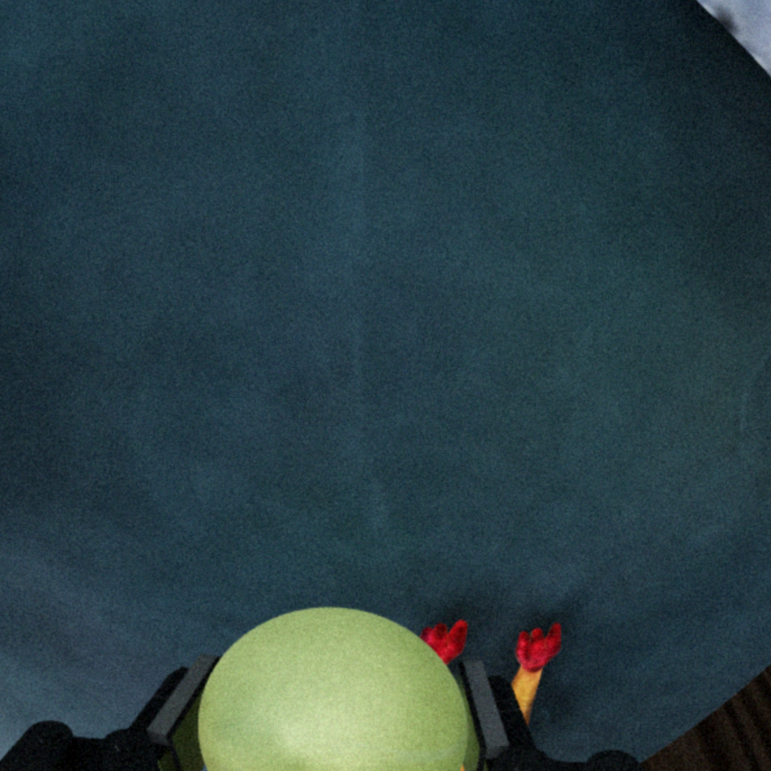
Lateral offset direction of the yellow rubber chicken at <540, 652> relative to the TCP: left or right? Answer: Right
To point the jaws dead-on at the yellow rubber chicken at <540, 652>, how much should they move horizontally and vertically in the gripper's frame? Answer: Right by 3.4 in / down by 2.2 in
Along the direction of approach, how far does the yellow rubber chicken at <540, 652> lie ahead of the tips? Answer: 3.2 in
